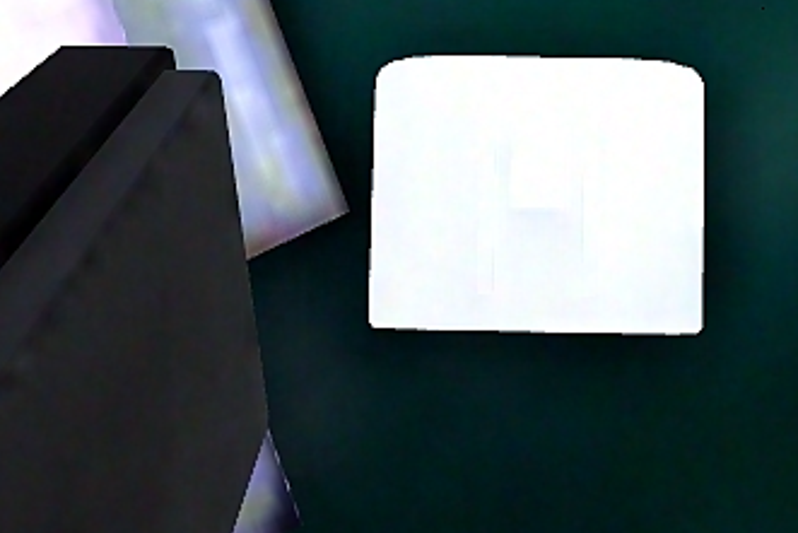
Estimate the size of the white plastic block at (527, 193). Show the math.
Physical span: about 2.8 cm
Endpoints: (374, 191), (703, 197)
Span in pixels = sqrt((703 - 374)^2 + (197 - 191)^2) = 329 px
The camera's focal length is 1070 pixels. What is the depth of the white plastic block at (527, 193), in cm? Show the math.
Depth = focal length * physical span / span in pixels = 1070 * 2.8 / 329 = 9.1 cm
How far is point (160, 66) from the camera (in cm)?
6.1
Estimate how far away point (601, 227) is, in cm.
8.9
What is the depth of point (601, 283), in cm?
8.8
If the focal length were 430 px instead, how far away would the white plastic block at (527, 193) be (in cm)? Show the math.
Depth = focal length * physical span / span in pixels = 430 * 2.8 / 329 = 3.7 cm
